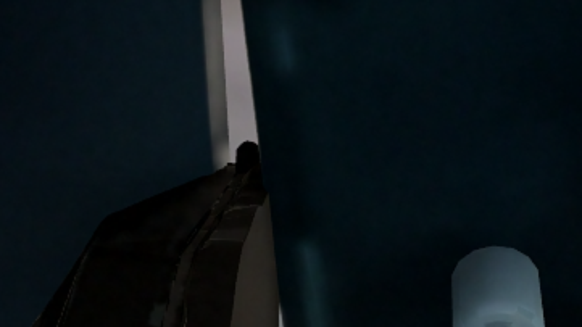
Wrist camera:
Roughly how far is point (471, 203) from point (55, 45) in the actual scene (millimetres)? 37 mm
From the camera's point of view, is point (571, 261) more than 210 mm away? No
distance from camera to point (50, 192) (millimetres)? 104 mm
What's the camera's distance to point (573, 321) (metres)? 0.101 m
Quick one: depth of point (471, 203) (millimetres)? 95 mm
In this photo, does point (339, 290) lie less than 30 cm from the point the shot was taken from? Yes
